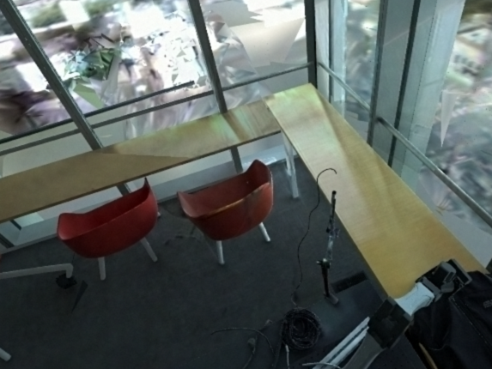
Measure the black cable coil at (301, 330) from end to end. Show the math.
True span ≈ 15.6 cm
Edges: (282, 321), (319, 339)
Span in the image = √((319 − 282)² + (339 − 321)²) = 41 px
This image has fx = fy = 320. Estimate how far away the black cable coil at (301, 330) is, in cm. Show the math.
Depth = focal length × true span ÷ span in the image = 320 × 15.6 ÷ 41 = 121.8 cm
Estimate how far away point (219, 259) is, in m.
2.39
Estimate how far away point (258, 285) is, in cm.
225.0
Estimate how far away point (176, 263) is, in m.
2.46
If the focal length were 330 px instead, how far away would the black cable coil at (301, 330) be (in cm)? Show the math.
Depth = focal length × true span ÷ span in the image = 330 × 15.6 ÷ 41 = 125.6 cm
